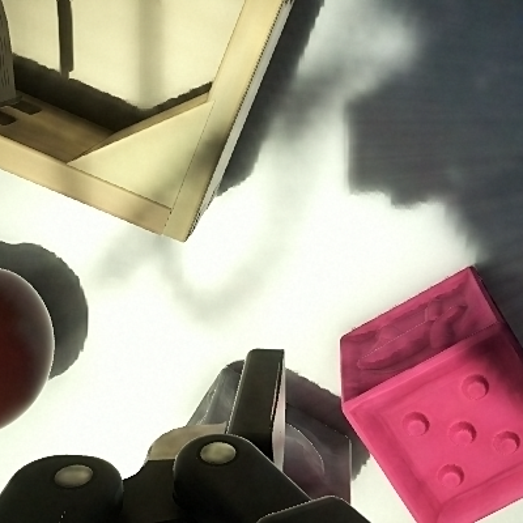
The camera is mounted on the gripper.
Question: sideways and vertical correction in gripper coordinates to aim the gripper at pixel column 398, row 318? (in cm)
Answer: left by 0.6 and down by 2.6

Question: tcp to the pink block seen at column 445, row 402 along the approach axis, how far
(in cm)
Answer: 6.5

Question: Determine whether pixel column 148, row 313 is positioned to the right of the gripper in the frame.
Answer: No

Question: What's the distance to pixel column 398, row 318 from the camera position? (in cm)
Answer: 28.2

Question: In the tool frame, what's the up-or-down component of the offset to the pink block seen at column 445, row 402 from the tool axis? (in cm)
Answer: down by 3.6

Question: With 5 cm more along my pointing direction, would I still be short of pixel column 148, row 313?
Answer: Yes

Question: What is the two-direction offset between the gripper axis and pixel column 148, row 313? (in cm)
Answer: left by 9.3 and down by 2.7

